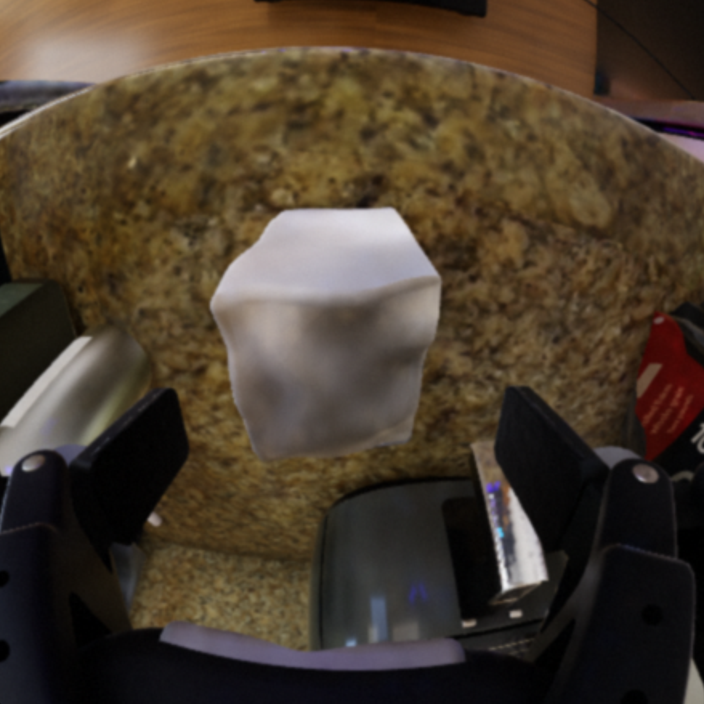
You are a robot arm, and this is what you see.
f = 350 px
- Quick check: how far is the point at <199, 101> from the white small box @ <318, 343>? Answer in centimetres. Number only.
= 17.2
- What distance separates the white small box @ <318, 343> from the camera? Answer in centimetres. Number only.
= 10.5
- camera to the point at <350, 637> longer than camera to the point at <199, 101>? (yes/no)
= yes
- Am I right that the point at <244, 113> is closer to the camera than the point at <193, 307>, or not? (yes/no)
= yes
